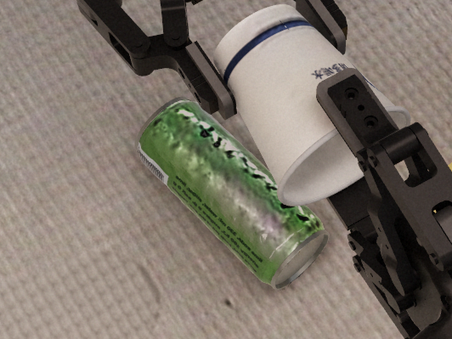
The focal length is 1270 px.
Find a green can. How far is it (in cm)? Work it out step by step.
Pixel: (222, 161)
Edges: (153, 113), (307, 267)
Apparent size = sqrt((307 - 153)^2 + (267 - 113)^2) = 218 px
Real size: about 14.7 cm
Depth = focal length * real size / apparent size = 1270 * 14.7 / 218 = 85.6 cm
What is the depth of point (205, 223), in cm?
86.0
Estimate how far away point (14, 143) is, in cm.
92.8
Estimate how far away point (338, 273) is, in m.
0.868
